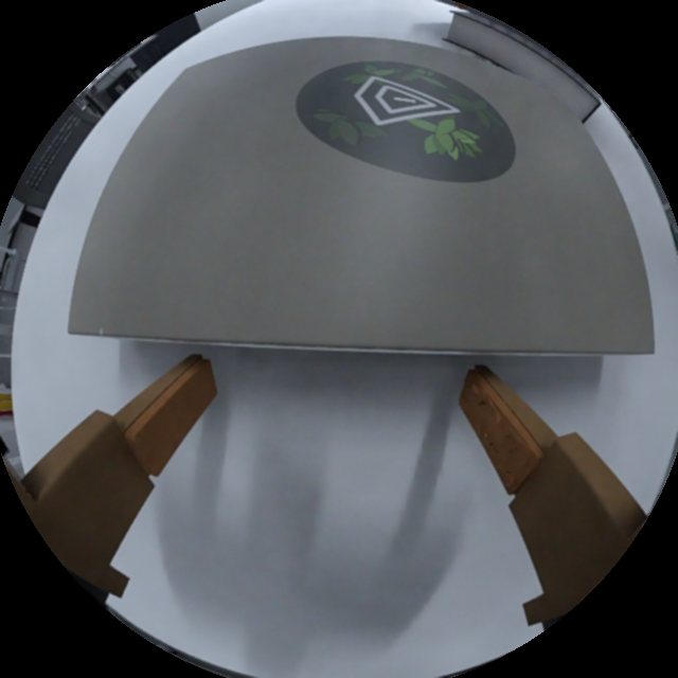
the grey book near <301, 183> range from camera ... 4.9 cm
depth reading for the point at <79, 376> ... 8.5 cm
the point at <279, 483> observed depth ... 8.0 cm
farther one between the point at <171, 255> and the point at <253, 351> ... the point at <253, 351>
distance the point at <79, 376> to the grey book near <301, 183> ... 15.9 cm
